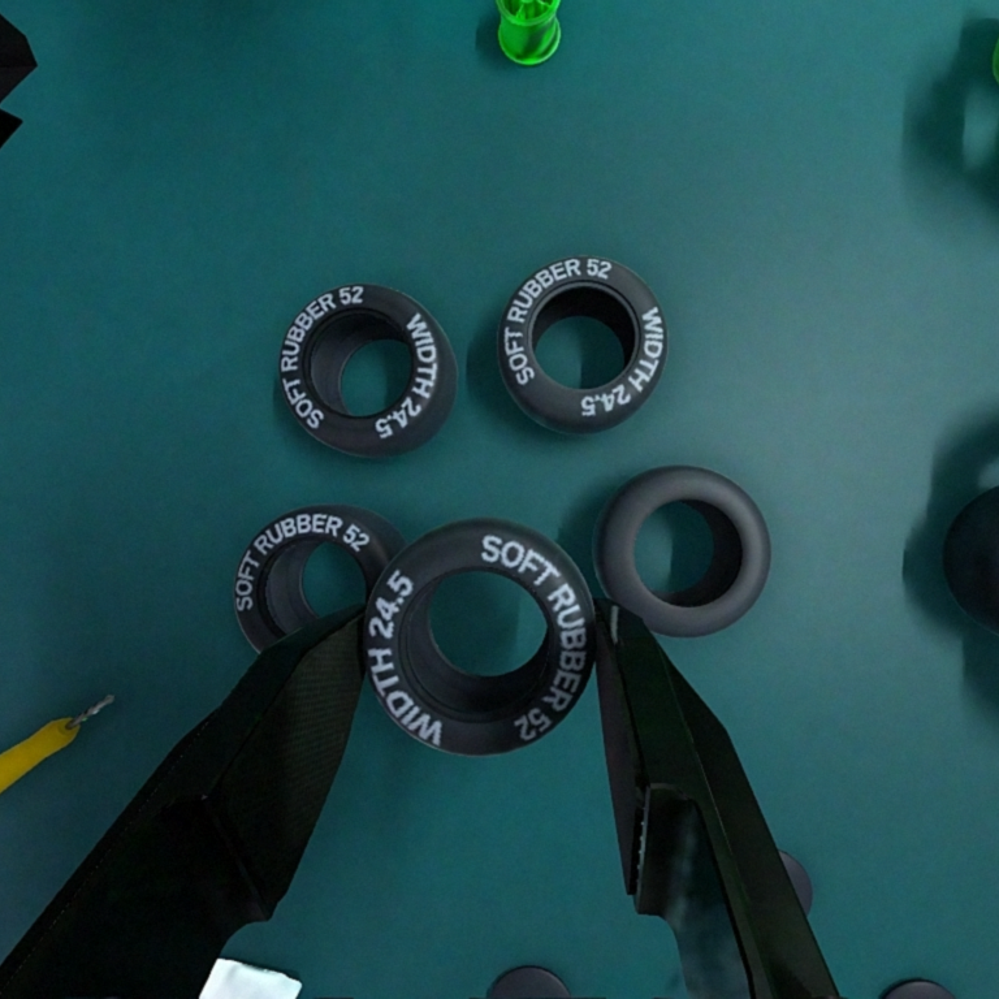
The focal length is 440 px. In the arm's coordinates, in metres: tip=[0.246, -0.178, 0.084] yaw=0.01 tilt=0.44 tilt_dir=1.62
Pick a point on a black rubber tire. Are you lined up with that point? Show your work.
Black rubber tire: pixel (604, 294)
Going straight down, the gripper lands at: (503, 585)
Error right in the image ~ 0.032 m
Error up in the image ~ 0.093 m
Image right, in the arm's axes = (cos(yaw), sin(yaw)) = (cos(0.01), sin(0.01)) = (1.000, 0.010)
Image up, in the arm's axes = (-sin(yaw), cos(yaw)) = (-0.010, 1.000)
Move = error right * image right + error up * image up = 0.032 * (1.000, 0.010) + 0.093 * (-0.010, 1.000) = (0.031, 0.093) m
Target = tip + move = (0.246, -0.178) + (0.031, 0.093) = (0.277, -0.085) m
Length of the move = sqrt(0.031**2 + 0.093**2) = 0.098 m
Lined up (within 0.02 m)? 0.098 >= 0.02, so no
